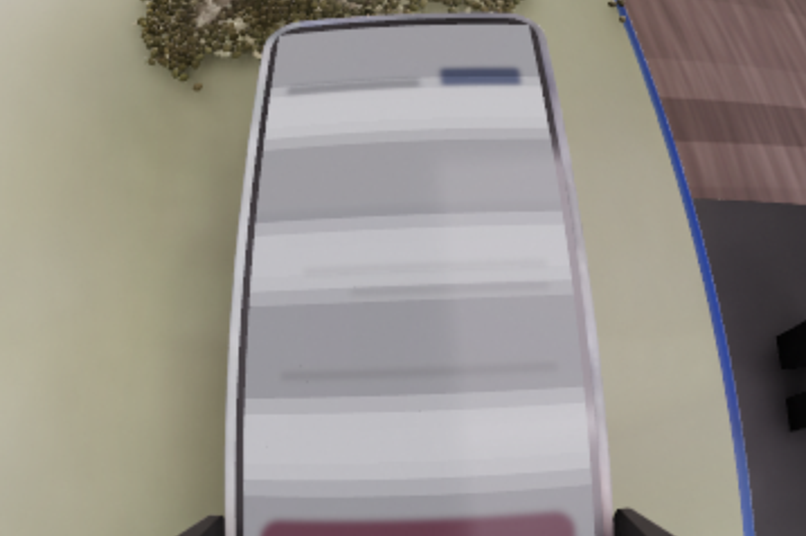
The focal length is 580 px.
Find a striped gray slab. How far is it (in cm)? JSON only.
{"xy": [377, 228], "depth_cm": 12.1}
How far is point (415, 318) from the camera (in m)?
0.115
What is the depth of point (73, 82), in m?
0.243
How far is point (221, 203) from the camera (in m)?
0.218
